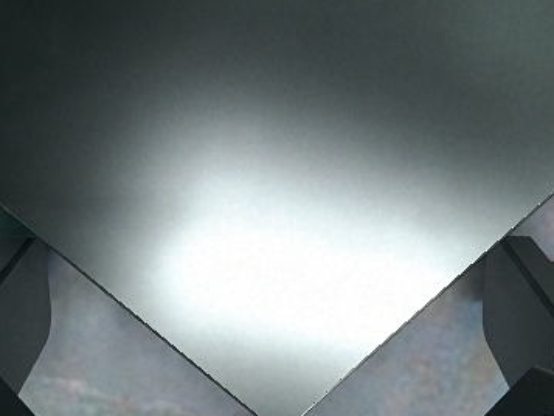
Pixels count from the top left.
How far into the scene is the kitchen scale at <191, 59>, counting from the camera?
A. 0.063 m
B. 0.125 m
B. 0.125 m
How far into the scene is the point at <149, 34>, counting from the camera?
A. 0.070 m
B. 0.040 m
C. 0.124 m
C. 0.124 m
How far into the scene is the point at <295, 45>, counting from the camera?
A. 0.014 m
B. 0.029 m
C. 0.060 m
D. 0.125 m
D. 0.125 m
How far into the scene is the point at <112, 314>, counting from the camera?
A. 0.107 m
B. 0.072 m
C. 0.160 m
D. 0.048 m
C. 0.160 m
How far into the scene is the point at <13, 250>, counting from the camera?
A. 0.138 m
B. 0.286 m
A. 0.138 m
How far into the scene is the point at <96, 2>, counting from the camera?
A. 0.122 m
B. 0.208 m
A. 0.122 m
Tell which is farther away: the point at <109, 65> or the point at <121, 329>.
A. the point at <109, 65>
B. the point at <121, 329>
B. the point at <121, 329>
